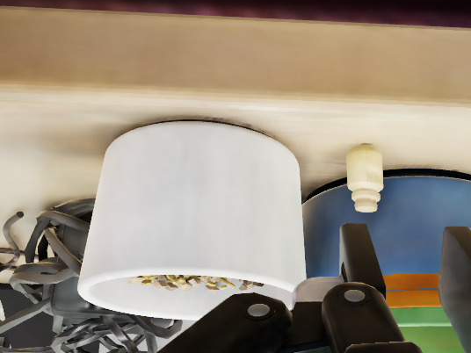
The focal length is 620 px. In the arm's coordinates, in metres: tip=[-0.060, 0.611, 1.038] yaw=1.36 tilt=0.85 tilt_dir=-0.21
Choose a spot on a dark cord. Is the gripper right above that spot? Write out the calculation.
Dark cord: pixel (10, 241)
Going straight down, the gripper lands: above the image
Gap right in the image ≈ -0.181 m
Gap up in the image ≈ -0.164 m
Image right, in the arm's axes = (cos(yaw), sin(yaw)) = (cos(1.36), sin(1.36)) = (0.209, 0.978)
Image up, in the arm's axes = (-sin(yaw), cos(yaw)) = (-0.978, 0.209)
Move = gap right · image right + gap up · image up = -0.181 · (0.209, 0.978) + (-0.164) · (-0.978, 0.209) = (0.123, -0.211) m
Target = tip + move = (-0.060, 0.611) + (0.123, -0.211) = (0.063, 0.400) m
Distance to move = √(0.123² + (-0.211)²) = 0.244 m
Lined up (within 0.02 m)? 0.244 ≥ 0.02, so no
